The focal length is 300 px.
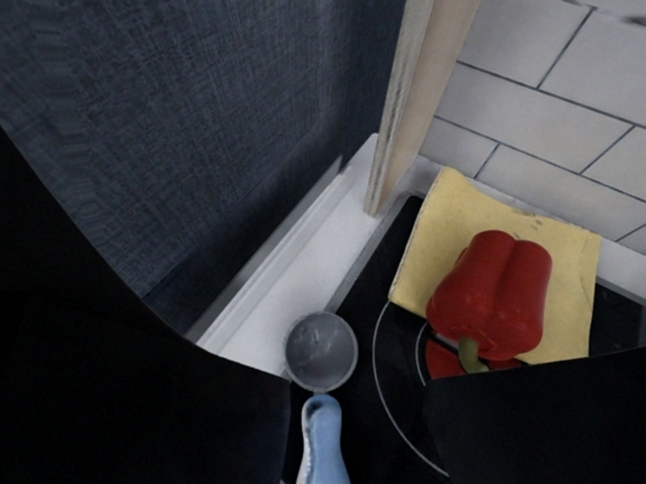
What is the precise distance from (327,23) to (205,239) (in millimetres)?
217

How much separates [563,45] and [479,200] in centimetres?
8.8

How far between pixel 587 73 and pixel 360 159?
0.443 feet

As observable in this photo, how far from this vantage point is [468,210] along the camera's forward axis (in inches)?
7.67

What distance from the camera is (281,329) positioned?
0.170 m

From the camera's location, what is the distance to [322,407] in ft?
0.423

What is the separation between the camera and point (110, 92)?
14.0 centimetres

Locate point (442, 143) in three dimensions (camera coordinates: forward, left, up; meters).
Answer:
(0.218, -0.088, 0.073)

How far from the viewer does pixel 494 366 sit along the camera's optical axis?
0.158 m

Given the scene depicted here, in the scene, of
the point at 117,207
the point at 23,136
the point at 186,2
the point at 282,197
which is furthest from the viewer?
the point at 282,197

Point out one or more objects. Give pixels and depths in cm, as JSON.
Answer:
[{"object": "ladle", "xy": [317, 356], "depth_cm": 15.8}, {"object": "red capsicum", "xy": [512, 319], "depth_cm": 11.9}]

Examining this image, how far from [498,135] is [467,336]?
0.134m

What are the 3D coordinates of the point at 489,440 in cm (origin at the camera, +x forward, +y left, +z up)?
(5.5, -3.1, -3.7)

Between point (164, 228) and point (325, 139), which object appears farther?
point (325, 139)

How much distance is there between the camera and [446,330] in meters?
0.145

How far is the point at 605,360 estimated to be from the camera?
0.109 ft

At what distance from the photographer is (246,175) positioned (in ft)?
0.871

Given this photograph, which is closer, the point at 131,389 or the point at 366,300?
the point at 131,389
